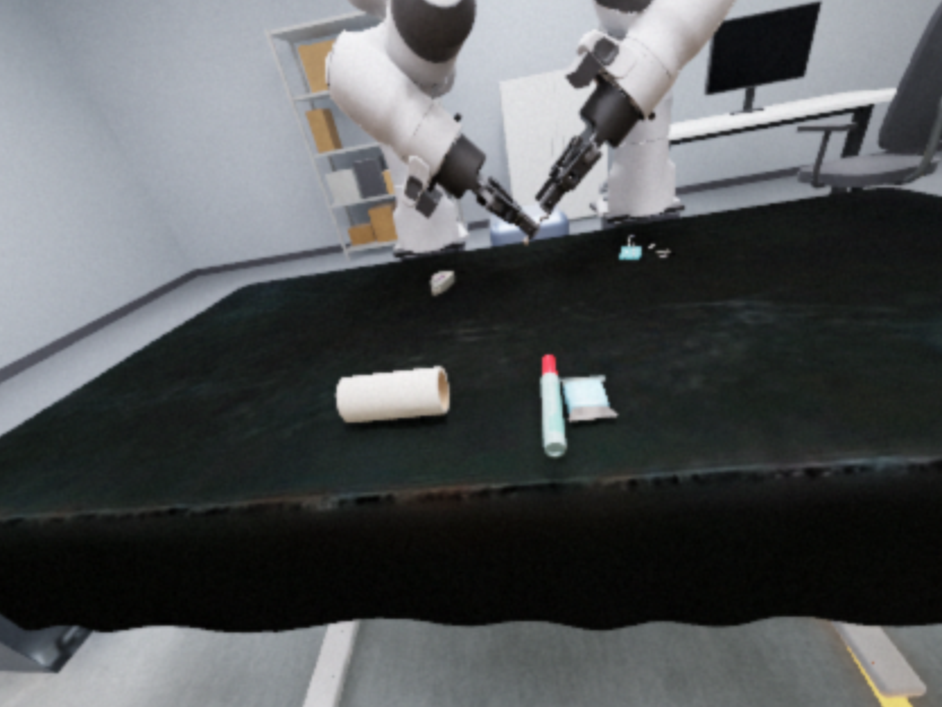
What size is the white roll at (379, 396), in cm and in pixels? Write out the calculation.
Actual size ~ 10.9 cm
Opposite edges: (336, 401), (449, 389)
Apparent size = sqrt((449 - 336)**2 + (401 - 389)**2) = 114 px
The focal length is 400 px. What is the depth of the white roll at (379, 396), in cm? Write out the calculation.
Distance = focal length * actual size / apparent size = 400 * 10.9 / 114 = 38.2 cm
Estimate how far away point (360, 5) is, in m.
0.722
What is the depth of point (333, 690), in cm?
85.8
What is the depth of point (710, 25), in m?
0.490
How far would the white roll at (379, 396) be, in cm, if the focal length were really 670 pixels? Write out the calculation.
Distance = focal length * actual size / apparent size = 670 * 10.9 / 114 = 64.1 cm
